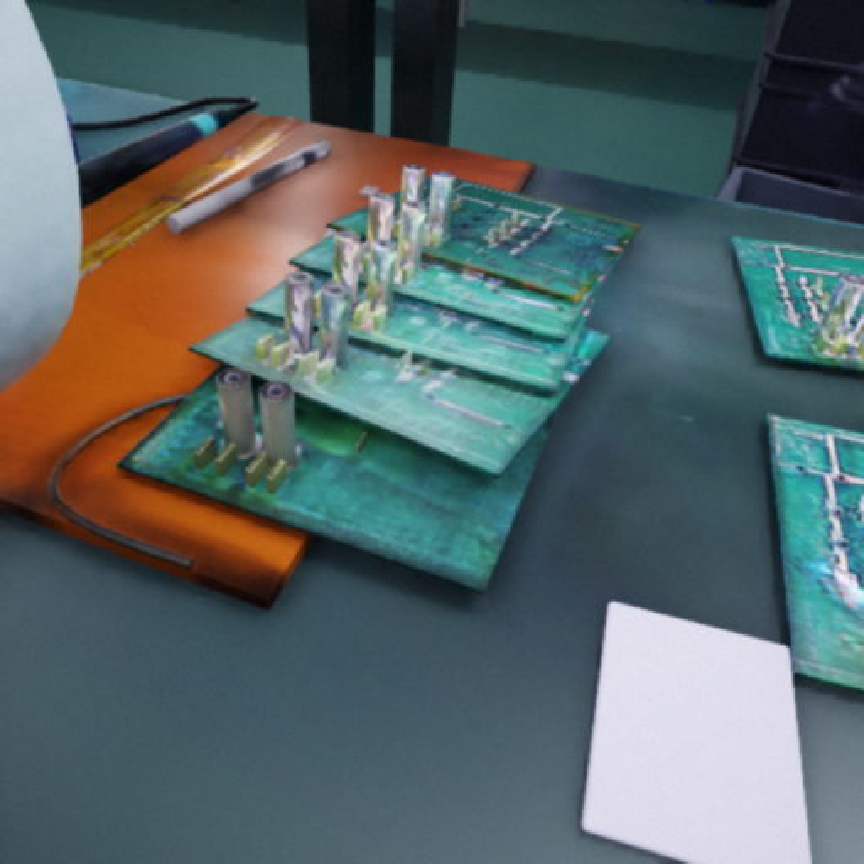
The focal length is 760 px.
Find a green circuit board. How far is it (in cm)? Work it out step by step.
Pixel: (358, 387)
Endpoints: (207, 336), (558, 406)
Apparent size = √((558 − 207)² + (406 − 336)²) = 358 px
Actual size ≈ 13.5 cm
Distance from the camera = focal length × actual size / apparent size = 760 × 13.5 / 358 = 28.7 cm
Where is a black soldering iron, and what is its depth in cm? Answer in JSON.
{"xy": [98, 171], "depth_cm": 41.8}
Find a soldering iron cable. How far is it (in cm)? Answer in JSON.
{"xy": [135, 120], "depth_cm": 51.5}
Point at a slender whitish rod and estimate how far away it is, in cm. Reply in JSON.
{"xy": [228, 194], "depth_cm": 40.4}
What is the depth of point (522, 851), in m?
0.176
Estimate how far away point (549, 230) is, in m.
0.396
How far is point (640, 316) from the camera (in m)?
0.364
